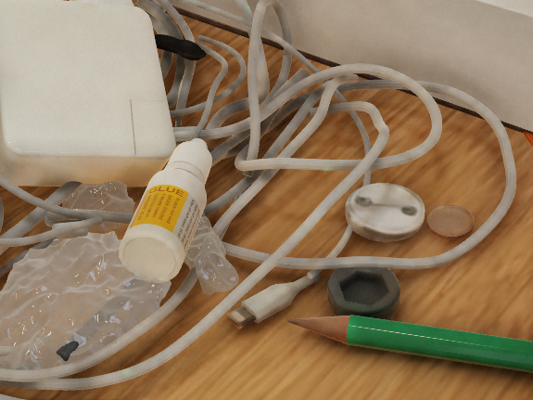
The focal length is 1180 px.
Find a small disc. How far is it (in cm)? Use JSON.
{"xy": [446, 221], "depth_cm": 46.9}
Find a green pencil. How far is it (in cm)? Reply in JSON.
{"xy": [429, 338], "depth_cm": 41.3}
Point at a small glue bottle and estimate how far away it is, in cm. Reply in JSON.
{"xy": [153, 223], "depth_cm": 42.0}
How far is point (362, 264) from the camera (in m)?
0.442
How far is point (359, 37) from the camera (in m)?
0.539
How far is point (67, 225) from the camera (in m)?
0.440
